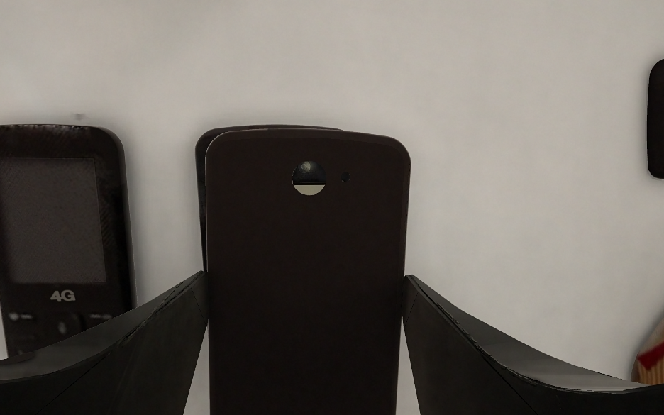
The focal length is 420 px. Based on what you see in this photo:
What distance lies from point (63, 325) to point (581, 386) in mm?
194

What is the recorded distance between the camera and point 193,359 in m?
0.13

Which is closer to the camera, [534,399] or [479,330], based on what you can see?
[534,399]

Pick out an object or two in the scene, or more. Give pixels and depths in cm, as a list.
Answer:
- black back cover (338,350): 14.8 cm

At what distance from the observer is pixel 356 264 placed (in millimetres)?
144

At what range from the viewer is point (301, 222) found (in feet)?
0.46

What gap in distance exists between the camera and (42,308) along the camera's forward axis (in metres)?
0.18

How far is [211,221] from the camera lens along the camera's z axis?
14.0 cm

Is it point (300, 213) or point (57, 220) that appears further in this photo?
point (57, 220)

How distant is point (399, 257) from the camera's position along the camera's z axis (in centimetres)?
14.4

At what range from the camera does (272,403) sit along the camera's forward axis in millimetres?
151

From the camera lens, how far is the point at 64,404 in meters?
0.07

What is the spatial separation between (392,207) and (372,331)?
4.4 centimetres

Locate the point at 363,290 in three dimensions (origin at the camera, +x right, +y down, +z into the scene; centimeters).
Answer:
(1.1, 2.9, 14.5)

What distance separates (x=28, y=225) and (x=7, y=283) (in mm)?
28

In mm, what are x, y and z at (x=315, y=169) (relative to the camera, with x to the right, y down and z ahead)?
(-7, -16, 177)

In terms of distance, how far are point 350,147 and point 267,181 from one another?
0.096 ft

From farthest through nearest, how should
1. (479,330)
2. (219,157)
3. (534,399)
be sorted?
(219,157) > (479,330) > (534,399)
